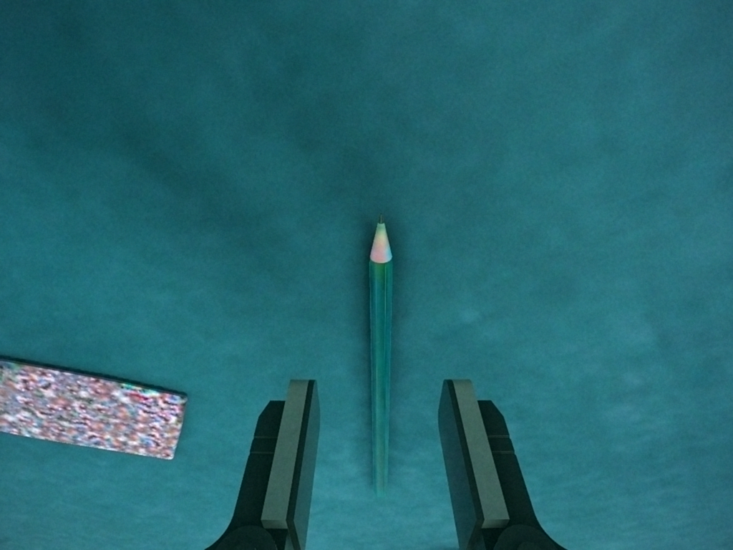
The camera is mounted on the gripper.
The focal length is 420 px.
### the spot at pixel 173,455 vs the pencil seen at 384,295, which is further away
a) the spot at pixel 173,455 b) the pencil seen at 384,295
a

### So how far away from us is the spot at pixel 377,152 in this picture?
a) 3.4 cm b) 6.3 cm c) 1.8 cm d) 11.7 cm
d

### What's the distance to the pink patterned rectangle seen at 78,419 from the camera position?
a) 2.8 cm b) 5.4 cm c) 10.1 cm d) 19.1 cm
d

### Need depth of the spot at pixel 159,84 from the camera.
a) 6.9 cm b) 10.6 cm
b

